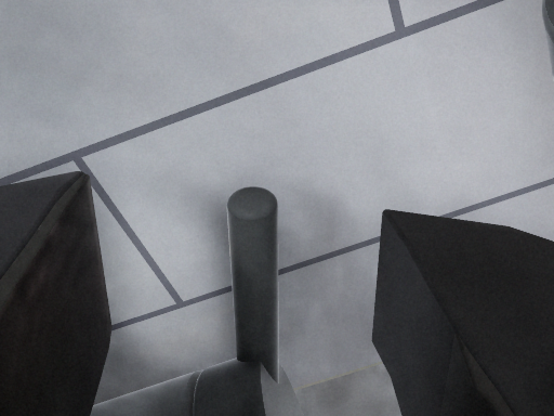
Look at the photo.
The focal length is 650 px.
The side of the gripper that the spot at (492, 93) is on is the right.
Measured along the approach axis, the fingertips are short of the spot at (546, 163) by 2.6 centimeters.
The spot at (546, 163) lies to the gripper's right.
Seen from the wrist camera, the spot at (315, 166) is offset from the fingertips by 1.0 centimeters right.
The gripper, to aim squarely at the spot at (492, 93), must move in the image up.
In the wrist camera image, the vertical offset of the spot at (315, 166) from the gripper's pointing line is 0.4 centimeters up.
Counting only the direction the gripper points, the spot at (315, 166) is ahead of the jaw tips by 2.1 centimeters.
